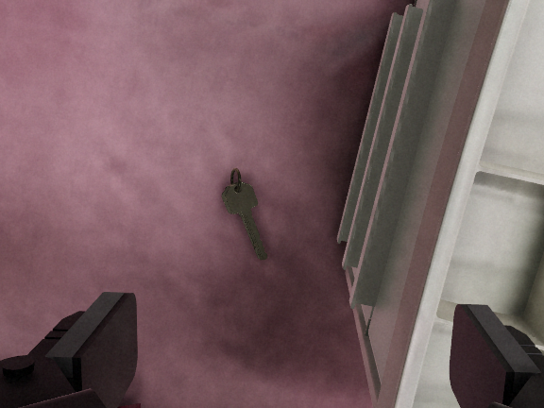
### What's the depth to the keys at (x=232, y=197)?
The camera is 429 mm from the keys at (x=232, y=197).

### Could you work out the distance between the keys at (x=232, y=197) and the spot at pixel (x=417, y=252)?
I'd say 213 mm.

### How far does the spot at pixel (x=493, y=15) lie from the point of view of this shot?
Approximately 206 mm.

### Is the spot at pixel (x=536, y=306) less than 100 mm away from where the picture was taken? Yes or no?
no

### Estimate depth: the spot at pixel (x=503, y=309).
The camera is 233 mm from the spot at pixel (x=503, y=309).

### Which of the spot at pixel (x=417, y=252) and the spot at pixel (x=396, y=314) is at the greater distance from the camera?
The spot at pixel (x=396, y=314) is deeper.

### What's the depth of the spot at pixel (x=431, y=1) in this frame?
280 mm, roughly.

### Determine the distance from the spot at pixel (x=503, y=309) to the spot at pixel (x=396, y=314).
About 54 mm apart.

